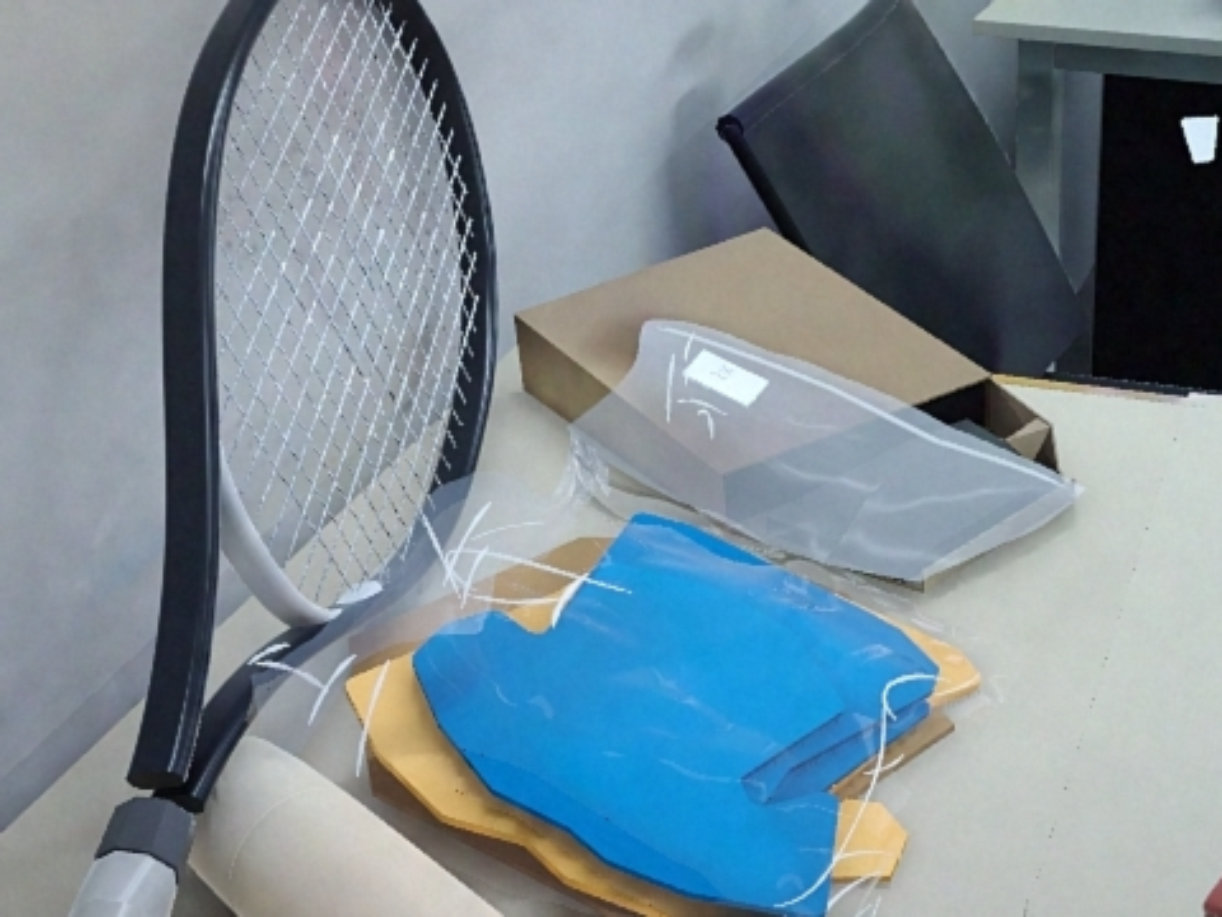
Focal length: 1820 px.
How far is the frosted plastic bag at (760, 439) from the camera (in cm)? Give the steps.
True span ≈ 20.5 cm
Endpoints: (625, 377), (997, 547)
Span in the image = sqrt((997 - 625)^2 + (547 - 377)^2) = 409 px
Distance from the camera = focal length * true span / span in the image = 1820 * 20.5 / 409 = 91.2 cm
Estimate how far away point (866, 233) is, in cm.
136.4
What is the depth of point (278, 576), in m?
0.727
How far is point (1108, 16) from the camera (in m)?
1.759
